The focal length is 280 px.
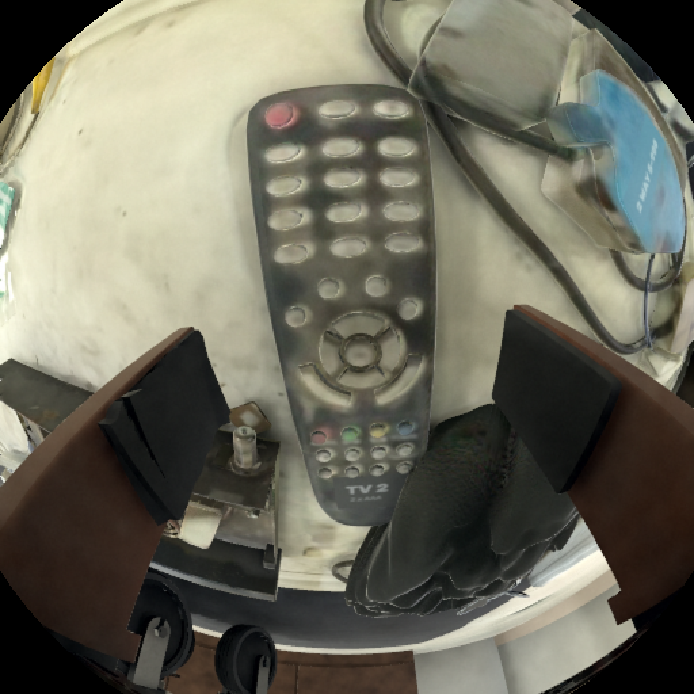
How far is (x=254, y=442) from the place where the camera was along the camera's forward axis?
10.2cm

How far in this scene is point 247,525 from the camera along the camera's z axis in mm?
155

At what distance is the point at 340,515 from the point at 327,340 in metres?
0.099

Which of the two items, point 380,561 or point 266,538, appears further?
point 266,538

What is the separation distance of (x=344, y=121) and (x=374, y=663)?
180.7 centimetres

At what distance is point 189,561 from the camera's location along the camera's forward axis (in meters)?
0.141

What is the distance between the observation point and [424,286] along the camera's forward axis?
0.083 meters

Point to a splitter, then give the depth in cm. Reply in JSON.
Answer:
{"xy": [605, 174], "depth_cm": 5.3}

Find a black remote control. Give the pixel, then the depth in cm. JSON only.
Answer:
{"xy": [335, 282], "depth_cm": 8.2}

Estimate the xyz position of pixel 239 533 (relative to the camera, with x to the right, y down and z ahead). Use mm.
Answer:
(-76, 131, 161)

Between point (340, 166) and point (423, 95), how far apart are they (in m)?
0.039

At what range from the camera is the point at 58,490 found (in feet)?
0.063

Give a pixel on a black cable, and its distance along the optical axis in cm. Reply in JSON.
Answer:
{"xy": [491, 190], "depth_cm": 7.8}

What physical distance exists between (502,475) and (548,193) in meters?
0.114

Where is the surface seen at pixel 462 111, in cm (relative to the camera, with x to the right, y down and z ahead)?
(3.7, -7.4, 6.3)

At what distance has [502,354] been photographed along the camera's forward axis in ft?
0.209

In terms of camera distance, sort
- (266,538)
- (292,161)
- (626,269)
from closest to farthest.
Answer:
(292,161), (626,269), (266,538)

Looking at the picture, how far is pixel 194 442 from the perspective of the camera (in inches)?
2.09

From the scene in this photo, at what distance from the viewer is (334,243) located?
3.00 inches

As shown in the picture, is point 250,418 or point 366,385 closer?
point 366,385
